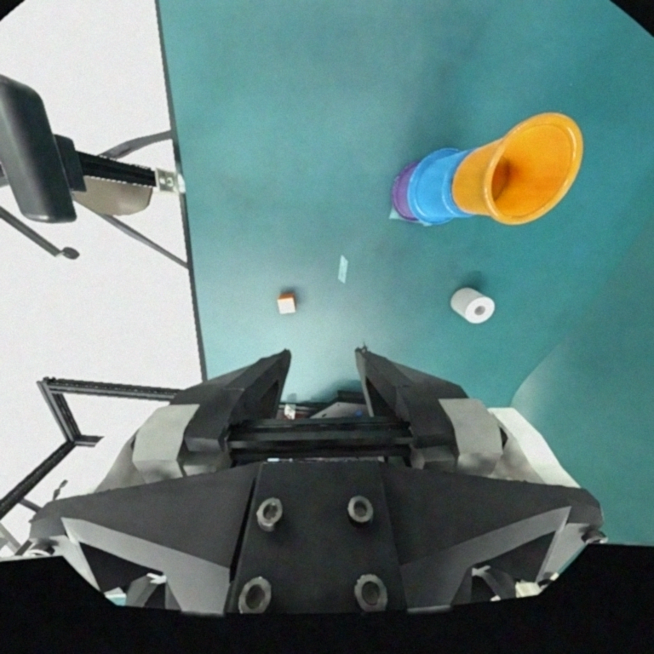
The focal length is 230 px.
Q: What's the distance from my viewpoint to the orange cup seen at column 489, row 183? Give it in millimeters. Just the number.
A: 153
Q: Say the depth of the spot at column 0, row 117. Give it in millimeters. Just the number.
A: 160
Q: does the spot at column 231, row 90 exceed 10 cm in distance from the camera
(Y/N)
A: Y
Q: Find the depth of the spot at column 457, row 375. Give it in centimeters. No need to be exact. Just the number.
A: 49
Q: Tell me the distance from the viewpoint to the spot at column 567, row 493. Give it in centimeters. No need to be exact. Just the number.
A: 6
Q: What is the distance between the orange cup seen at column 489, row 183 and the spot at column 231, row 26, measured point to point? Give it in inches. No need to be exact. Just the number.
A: 13
